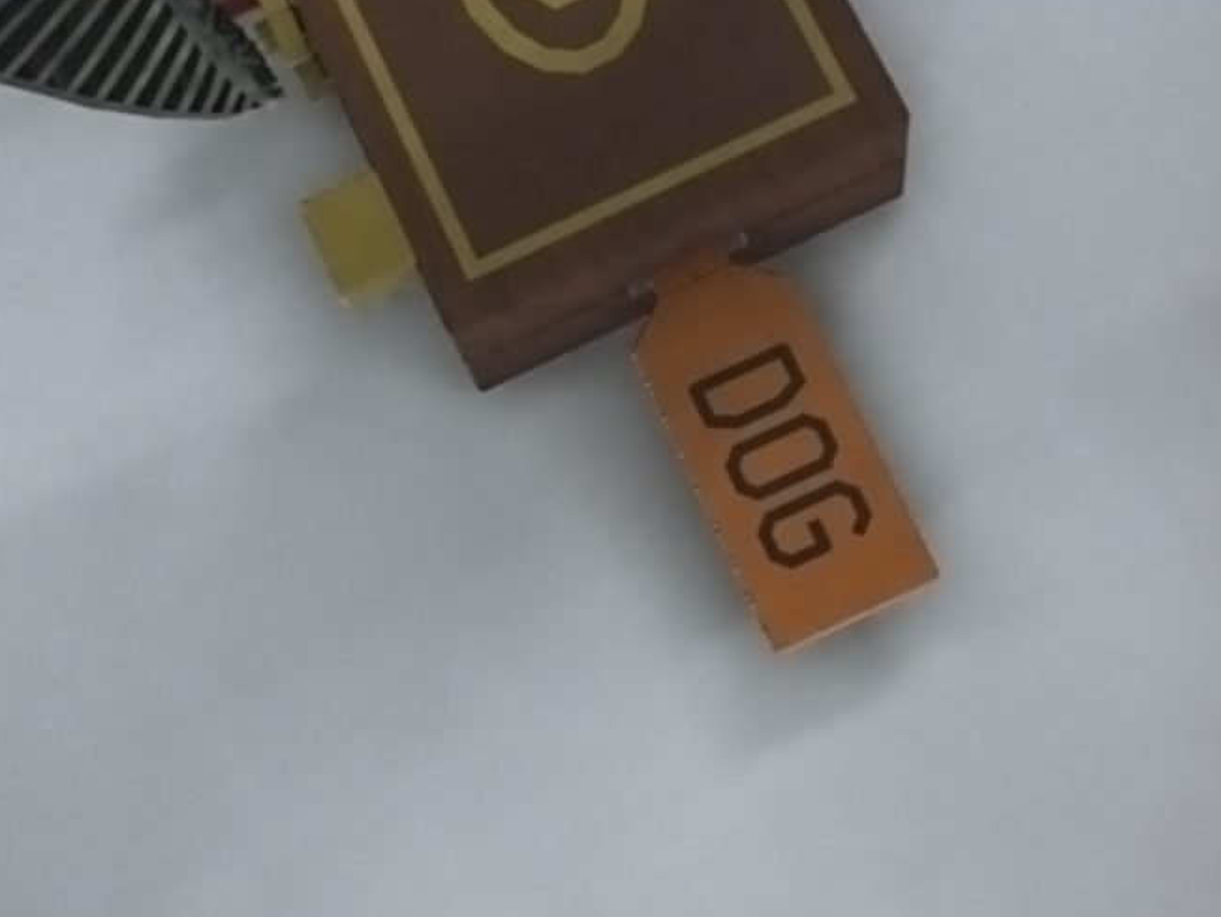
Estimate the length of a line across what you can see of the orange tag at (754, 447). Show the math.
Physical size ≈ 2.2 cm
Opposite edges: (691, 477), (852, 401)
Size in pixels = √((852 − 691)² + (477 − 401)²) = 178 px
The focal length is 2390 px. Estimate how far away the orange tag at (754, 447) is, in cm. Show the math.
Distance from the camera = focal length × physical size / size in pixels = 2390 × 2.2 / 178 = 29.5 cm
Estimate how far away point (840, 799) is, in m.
0.296
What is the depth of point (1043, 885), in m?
0.290
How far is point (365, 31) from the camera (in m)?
0.299
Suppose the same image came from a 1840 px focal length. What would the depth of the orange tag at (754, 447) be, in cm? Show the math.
Distance from the camera = focal length × physical size / size in pixels = 1840 × 2.2 / 178 = 22.7 cm
